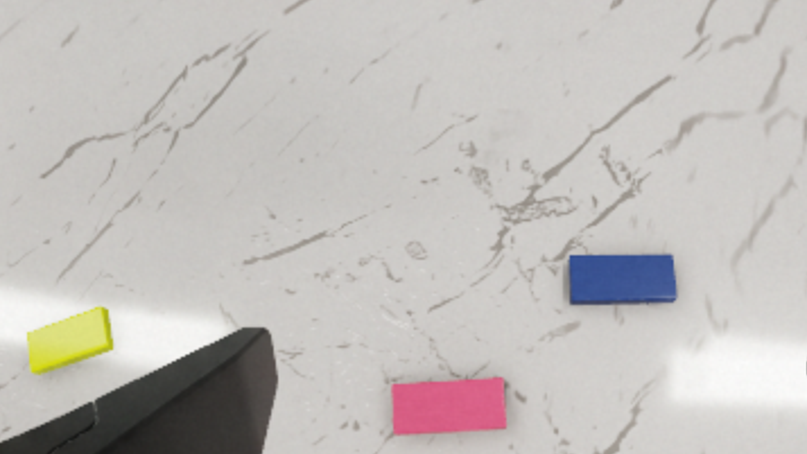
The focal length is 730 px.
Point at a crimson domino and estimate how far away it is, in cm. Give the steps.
Pixel: (435, 400)
Edge pixels: (393, 410), (503, 403)
Size in the image = sqrt((503 - 393)^2 + (410 - 403)^2) = 110 px
Real size ≈ 4.2 cm
Depth = focal length * real size / size in the image = 730 * 4.2 / 110 = 27.9 cm
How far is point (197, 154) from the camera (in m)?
0.323
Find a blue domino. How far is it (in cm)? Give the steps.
Pixel: (613, 276)
Edge pixels: (569, 281), (675, 278)
Size in the image = sqrt((675 - 569)^2 + (281 - 278)^2) = 106 px
Real size ≈ 4.4 cm
Depth = focal length * real size / size in the image = 730 * 4.4 / 106 = 30.3 cm
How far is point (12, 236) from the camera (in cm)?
31.1
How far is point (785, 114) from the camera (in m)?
0.324
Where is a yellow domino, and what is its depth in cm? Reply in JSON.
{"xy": [53, 342], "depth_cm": 28.5}
